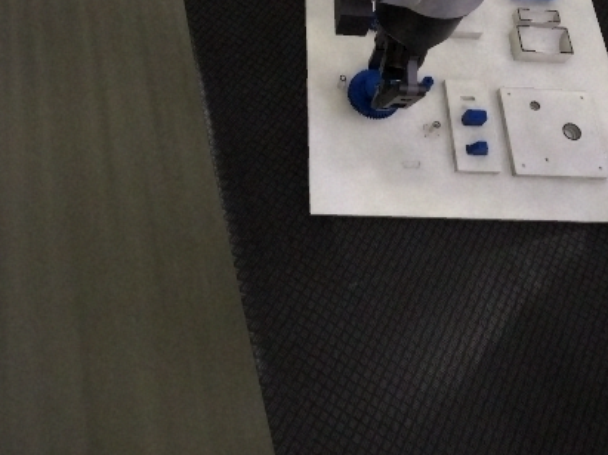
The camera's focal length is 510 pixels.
**Question:** Say the depth of the spot at (92, 327).
[A] 631 millimetres
[B] 2239 millimetres
[C] 1188 millimetres
**Answer:** C

**Question:** Report the depth value at the spot at (161, 401).
[A] 1170 millimetres
[B] 1708 millimetres
**Answer:** A

**Question:** Is the spot at (107, 409) further back in the scene than the spot at (323, 113)?
[A] No
[B] Yes
**Answer:** B

**Question:** Say whether the spot at (98, 89) sits closer to the lens than the spot at (34, 378) does.
[A] No
[B] Yes
**Answer:** A

**Question:** Give me the direct distance from the spot at (213, 325) to the spot at (323, 113).
[A] 430 millimetres
[B] 787 millimetres
**Answer:** B

**Question:** How far would I have to move to get from the spot at (161, 401) to the spot at (107, 409) in a straight line?
[A] 60 millimetres
[B] 115 millimetres
**Answer:** B

**Question:** So how far is the spot at (34, 378) from the spot at (98, 89)?
[A] 359 millimetres
[B] 729 millimetres
[C] 177 millimetres
**Answer:** B

